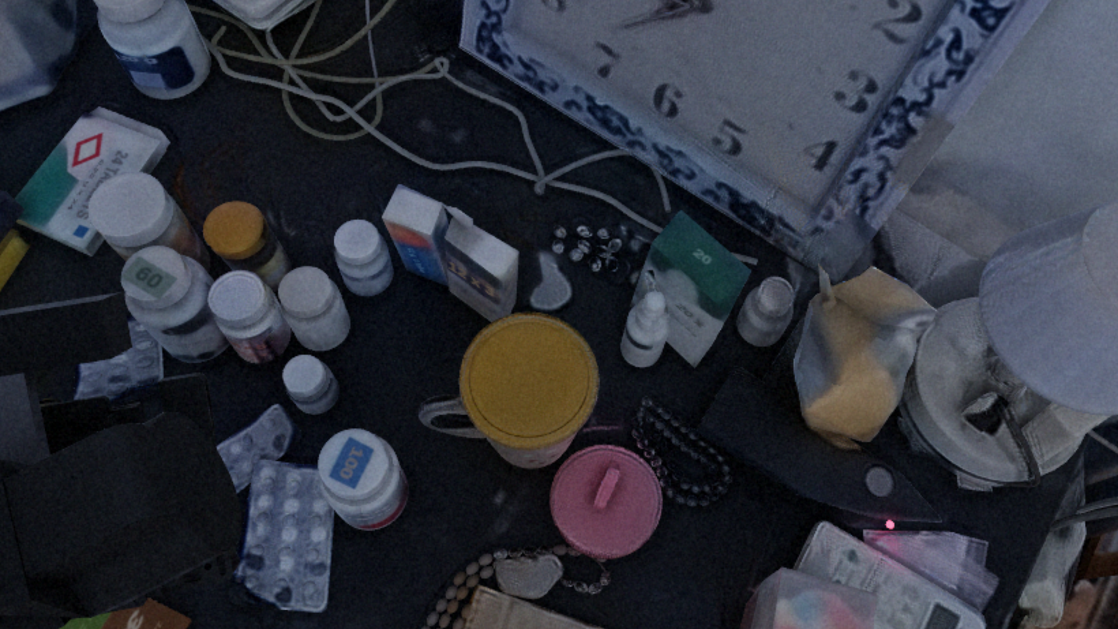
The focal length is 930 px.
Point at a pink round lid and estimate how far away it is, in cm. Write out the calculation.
Location: (604, 489)
Endpoints: (606, 445), (606, 559)
Size in the image = 559 − 445 = 114 px
Real size ≈ 7.5 cm
Distance from the camera = focal length × real size ÷ size in the image = 930 × 7.5 ÷ 114 = 61.2 cm
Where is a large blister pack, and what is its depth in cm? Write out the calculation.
Location: (301, 549)
Endpoints: (277, 608), (292, 462)
Size in the image = √((292 − 277)² + (608 − 462)²) = 147 px
Real size ≈ 9.3 cm
Distance from the camera = focal length × real size ÷ size in the image = 930 × 9.3 ÷ 147 = 58.8 cm
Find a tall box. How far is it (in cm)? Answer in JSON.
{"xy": [794, 609], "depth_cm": 52.1}
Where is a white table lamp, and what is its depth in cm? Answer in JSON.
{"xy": [1077, 355], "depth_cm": 51.1}
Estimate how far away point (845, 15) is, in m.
0.60
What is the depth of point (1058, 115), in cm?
59.8
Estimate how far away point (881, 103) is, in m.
0.62
